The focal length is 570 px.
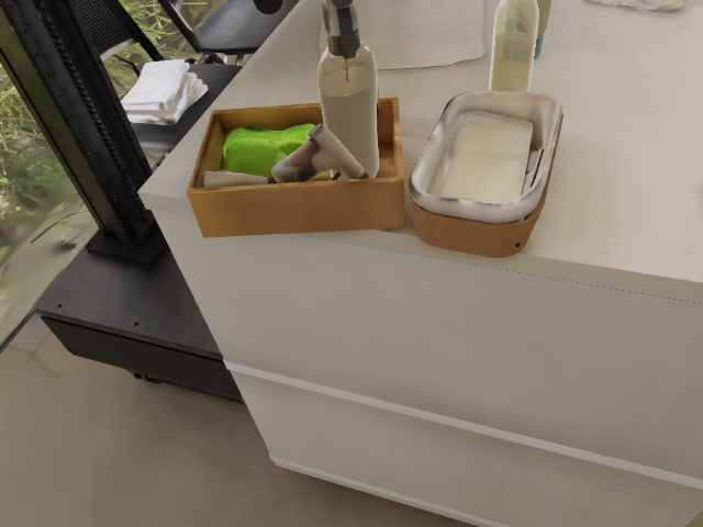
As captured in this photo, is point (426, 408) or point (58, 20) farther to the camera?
point (58, 20)

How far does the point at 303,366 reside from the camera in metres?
0.920

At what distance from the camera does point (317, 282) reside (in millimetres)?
735

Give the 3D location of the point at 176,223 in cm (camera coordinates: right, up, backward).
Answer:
(-22.8, 5.2, -73.9)

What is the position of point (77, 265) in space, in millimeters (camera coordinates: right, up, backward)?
(-632, -4, -1307)

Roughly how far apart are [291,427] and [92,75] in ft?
2.586

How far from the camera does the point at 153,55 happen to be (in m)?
1.842

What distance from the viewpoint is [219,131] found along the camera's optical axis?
0.698 metres

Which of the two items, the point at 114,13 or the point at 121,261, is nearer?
the point at 121,261

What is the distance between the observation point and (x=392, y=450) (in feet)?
3.464

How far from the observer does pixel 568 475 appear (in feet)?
2.974

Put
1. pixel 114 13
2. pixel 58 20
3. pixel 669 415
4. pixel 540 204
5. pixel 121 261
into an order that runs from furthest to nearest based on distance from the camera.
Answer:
pixel 114 13
pixel 121 261
pixel 58 20
pixel 669 415
pixel 540 204

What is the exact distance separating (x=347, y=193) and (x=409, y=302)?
18.4 cm

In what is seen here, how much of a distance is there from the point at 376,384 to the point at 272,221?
0.378 meters

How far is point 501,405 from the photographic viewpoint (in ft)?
2.671

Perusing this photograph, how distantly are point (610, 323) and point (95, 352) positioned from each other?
1.117 metres

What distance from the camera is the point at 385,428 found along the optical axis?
0.996 meters
